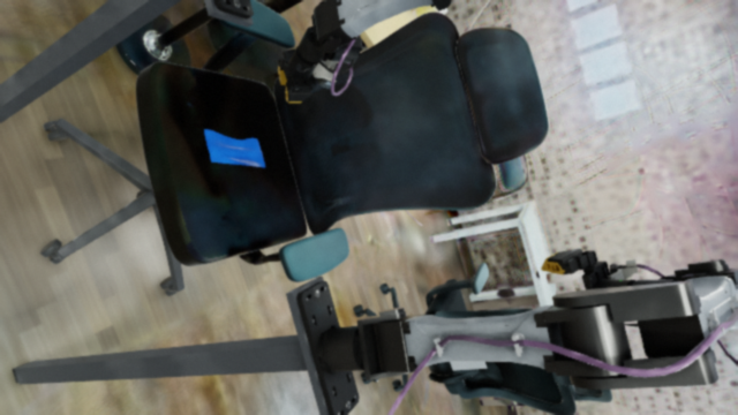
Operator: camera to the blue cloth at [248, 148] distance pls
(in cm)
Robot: 121.8 centimetres.
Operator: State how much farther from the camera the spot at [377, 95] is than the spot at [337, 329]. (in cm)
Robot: 59.8 centimetres.
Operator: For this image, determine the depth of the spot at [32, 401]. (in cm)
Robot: 114.3 centimetres.
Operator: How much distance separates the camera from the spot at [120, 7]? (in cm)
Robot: 73.1 centimetres.
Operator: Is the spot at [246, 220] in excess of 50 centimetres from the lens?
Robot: Yes.
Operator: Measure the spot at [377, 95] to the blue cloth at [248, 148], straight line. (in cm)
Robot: 39.2 centimetres.
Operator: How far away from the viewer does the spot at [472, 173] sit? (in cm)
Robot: 120.8 centimetres.
